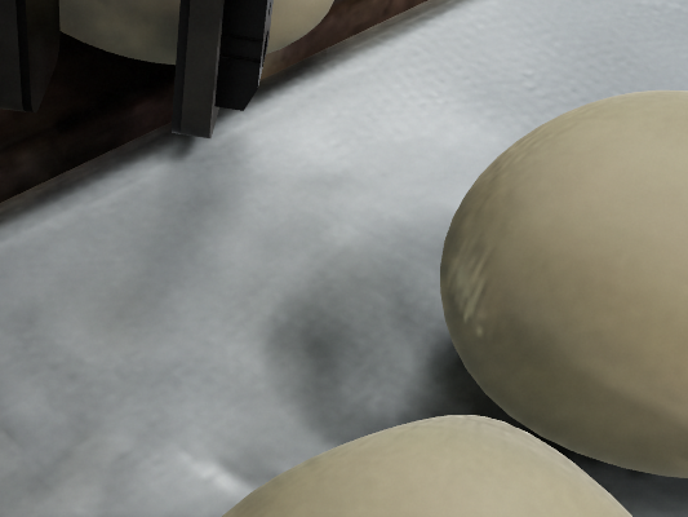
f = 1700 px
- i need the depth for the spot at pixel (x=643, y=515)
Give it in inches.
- 9.7 in
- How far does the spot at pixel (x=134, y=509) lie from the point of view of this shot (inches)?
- 9.4 in
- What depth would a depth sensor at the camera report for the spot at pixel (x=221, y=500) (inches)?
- 9.5 in
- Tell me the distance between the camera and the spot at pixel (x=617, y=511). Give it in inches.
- 7.8 in
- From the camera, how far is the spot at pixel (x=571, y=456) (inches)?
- 10.0 in
